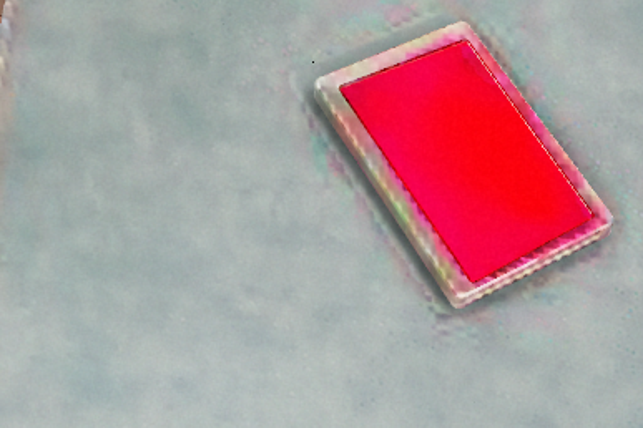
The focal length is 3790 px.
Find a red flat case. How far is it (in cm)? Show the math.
Pixel: (487, 191)
Edges: (387, 207), (533, 110)
Size in pixels = √((533 − 387)² + (207 − 110)²) = 175 px
Real size ≈ 8.3 cm
Distance = focal length × real size / size in pixels = 3790 × 8.3 / 175 = 179.8 cm
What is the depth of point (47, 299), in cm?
167.7
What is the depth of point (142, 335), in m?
1.673
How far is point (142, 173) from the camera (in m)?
1.716
